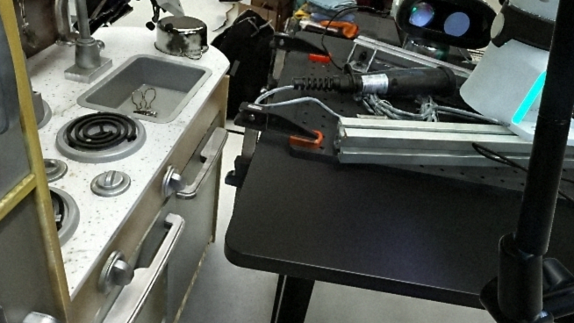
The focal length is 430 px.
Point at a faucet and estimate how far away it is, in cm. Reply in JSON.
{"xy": [85, 57], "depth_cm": 84.4}
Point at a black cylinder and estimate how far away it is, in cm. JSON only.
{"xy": [444, 81], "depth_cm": 64.2}
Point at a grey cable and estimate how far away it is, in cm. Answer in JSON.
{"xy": [400, 115], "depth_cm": 58.7}
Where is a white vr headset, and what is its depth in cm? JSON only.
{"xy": [468, 25], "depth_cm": 79.3}
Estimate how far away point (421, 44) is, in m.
0.79
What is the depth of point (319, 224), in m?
0.43
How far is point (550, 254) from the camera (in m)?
0.45
